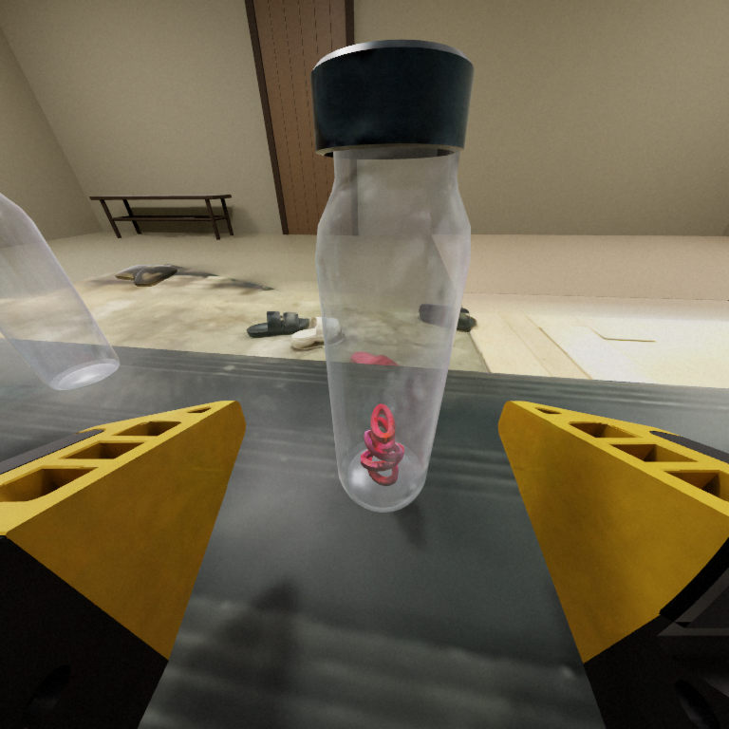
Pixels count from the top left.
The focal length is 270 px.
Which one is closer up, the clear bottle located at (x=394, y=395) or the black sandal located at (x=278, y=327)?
The clear bottle

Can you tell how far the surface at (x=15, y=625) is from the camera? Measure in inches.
1.4 inches

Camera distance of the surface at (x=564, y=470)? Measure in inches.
2.7 inches

